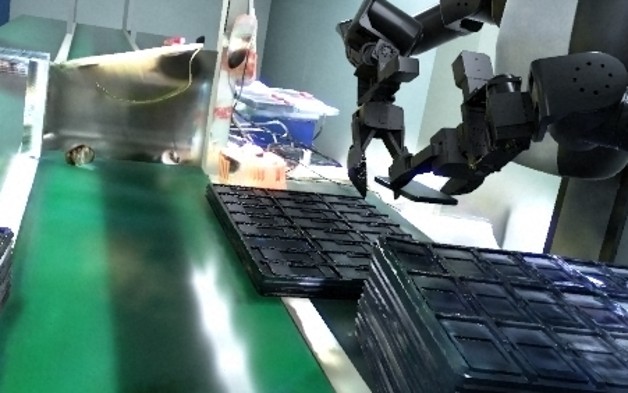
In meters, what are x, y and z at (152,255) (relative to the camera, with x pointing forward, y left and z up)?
(1.234, 0.279, -0.102)

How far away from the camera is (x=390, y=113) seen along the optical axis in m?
1.296

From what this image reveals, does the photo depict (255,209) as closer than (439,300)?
No

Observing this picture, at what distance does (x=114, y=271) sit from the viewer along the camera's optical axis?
1.140 m

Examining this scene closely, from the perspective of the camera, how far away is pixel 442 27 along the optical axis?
148.2cm

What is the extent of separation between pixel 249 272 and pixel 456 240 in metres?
0.887

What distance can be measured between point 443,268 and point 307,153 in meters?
1.062

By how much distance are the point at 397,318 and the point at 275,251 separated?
0.420 meters

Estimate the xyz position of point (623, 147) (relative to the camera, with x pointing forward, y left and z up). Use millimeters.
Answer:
(875, -369, 59)

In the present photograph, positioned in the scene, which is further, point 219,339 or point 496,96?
point 219,339

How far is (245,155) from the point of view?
1.762 metres

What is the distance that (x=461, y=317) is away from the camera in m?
0.784

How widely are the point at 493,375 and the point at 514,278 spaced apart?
0.307 m

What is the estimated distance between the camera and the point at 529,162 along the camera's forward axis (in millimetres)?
1268

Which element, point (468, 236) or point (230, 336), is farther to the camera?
point (468, 236)

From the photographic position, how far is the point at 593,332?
2.657 ft

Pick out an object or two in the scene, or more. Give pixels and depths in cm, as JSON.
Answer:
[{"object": "black tray grid", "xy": [276, 284], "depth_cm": 113.6}]

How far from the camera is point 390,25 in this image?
1.341m
